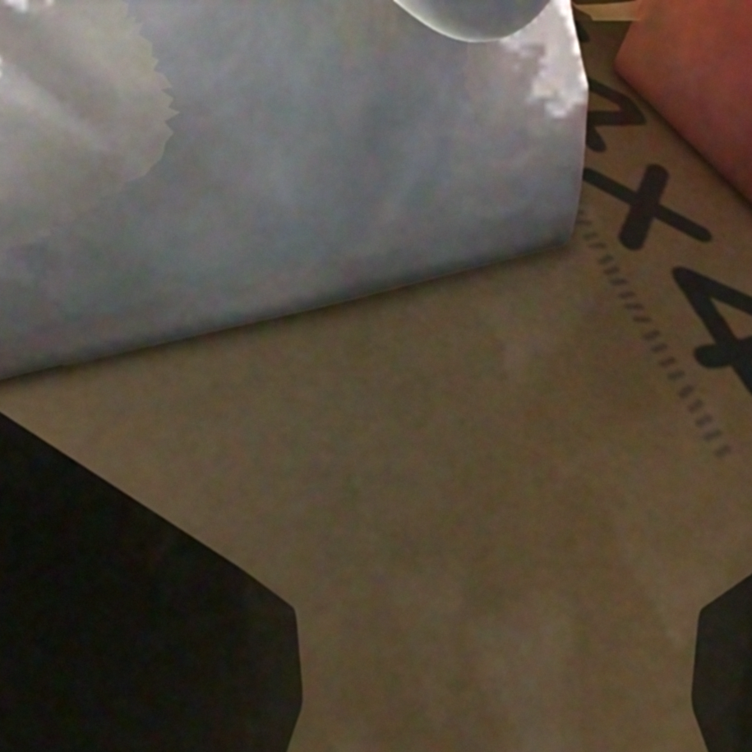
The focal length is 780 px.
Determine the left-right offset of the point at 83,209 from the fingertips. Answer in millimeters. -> The side-to-side move that centers the gripper on the point at 83,209 is 86 mm to the left.
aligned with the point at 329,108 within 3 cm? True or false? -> false
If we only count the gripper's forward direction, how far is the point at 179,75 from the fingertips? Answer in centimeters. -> To be level with the point at 179,75, the gripper must still advance 10.3 cm.
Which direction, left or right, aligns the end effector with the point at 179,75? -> Relative to the end effector, the point at 179,75 falls on the left.
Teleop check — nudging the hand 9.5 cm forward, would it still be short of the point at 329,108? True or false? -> true
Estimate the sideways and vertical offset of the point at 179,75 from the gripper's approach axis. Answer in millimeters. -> In gripper coordinates, pointing the fingers straight at the point at 179,75 calls for a shift of 65 mm to the left and 65 mm up.
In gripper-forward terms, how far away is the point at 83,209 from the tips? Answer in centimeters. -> For the fingertips to be even with the point at 83,209, the arm must advance 9.8 cm.
